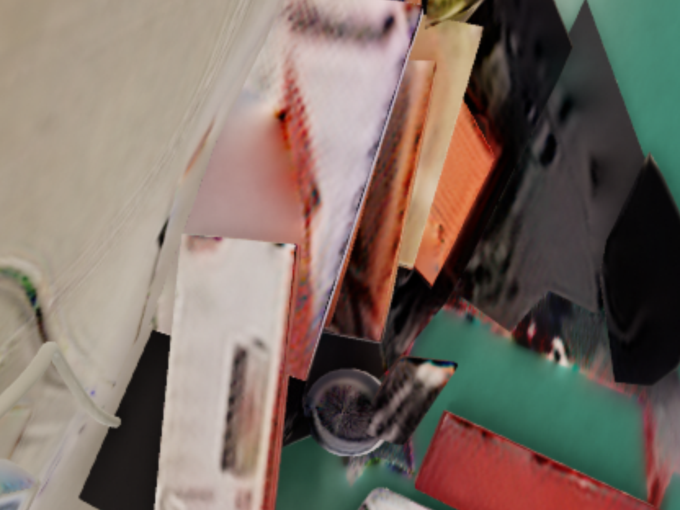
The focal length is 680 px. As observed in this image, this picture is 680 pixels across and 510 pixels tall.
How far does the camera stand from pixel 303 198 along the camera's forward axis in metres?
0.44

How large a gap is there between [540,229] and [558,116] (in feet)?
0.30

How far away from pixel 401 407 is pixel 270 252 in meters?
0.14

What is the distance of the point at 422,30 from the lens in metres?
0.52

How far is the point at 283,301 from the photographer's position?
16.03 inches

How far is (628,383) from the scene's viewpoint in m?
0.49

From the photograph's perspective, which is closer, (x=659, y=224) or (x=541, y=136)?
(x=659, y=224)

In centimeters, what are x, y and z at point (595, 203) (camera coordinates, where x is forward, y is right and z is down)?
(53.1, 19.1, -3.9)

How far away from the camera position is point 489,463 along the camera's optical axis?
0.47m

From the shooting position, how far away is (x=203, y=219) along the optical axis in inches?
17.50

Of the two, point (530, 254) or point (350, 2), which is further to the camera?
point (530, 254)

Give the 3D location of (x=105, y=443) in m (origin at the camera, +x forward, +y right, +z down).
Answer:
(0.443, -0.156, 0.126)

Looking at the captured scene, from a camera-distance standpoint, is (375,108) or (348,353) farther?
(348,353)

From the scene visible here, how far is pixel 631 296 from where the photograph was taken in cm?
49.9

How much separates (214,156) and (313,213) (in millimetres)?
81

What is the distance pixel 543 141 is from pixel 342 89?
18.2cm

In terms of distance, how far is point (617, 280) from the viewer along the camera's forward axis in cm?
50.1
